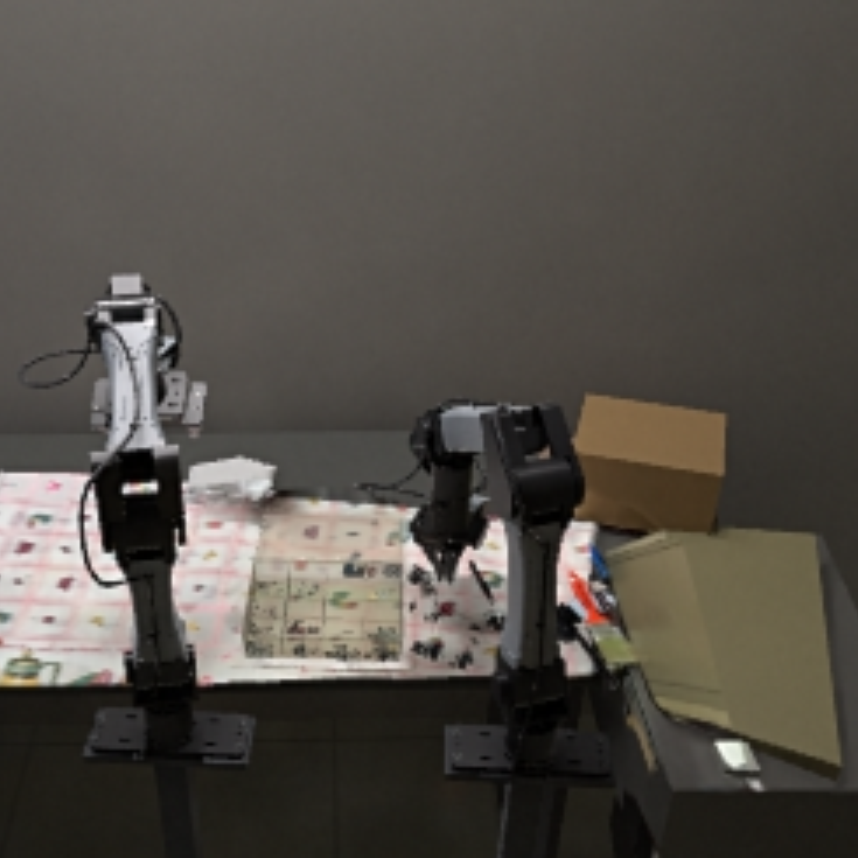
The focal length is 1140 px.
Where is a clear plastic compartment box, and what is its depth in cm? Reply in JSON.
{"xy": [348, 600], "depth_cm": 163.2}
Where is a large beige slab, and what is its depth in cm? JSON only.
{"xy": [723, 611], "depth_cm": 165.0}
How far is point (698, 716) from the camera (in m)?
1.491
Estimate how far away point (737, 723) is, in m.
1.474
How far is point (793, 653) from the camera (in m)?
1.566
